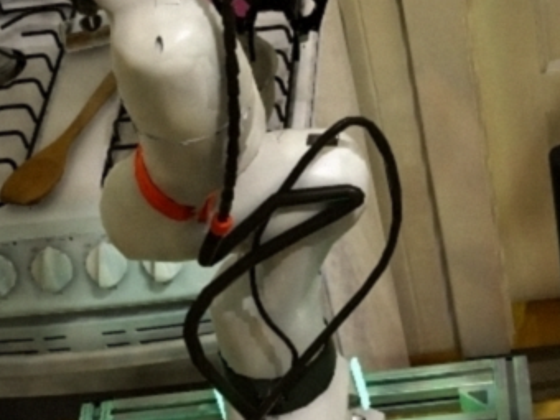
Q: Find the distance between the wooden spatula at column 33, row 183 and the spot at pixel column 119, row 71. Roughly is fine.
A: 0.8 m
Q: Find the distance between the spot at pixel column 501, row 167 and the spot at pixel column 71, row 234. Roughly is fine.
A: 1.1 m
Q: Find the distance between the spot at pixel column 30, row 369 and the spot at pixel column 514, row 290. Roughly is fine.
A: 1.2 m
